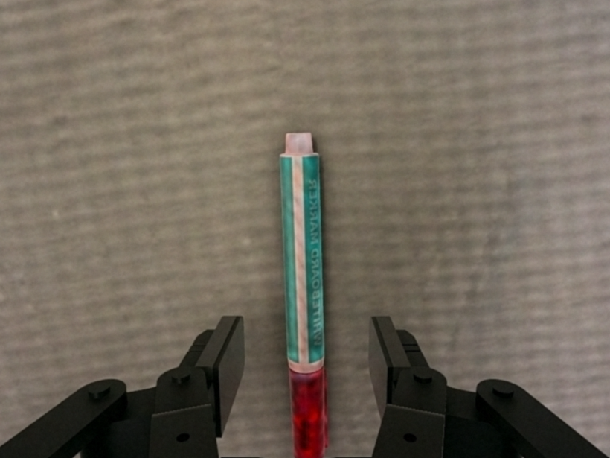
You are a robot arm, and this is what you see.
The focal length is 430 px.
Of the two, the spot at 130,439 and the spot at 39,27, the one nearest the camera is the spot at 130,439.
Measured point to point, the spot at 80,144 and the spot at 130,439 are 12.8 cm apart.
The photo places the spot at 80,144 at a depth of 18.6 cm.
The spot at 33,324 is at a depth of 20.5 cm.
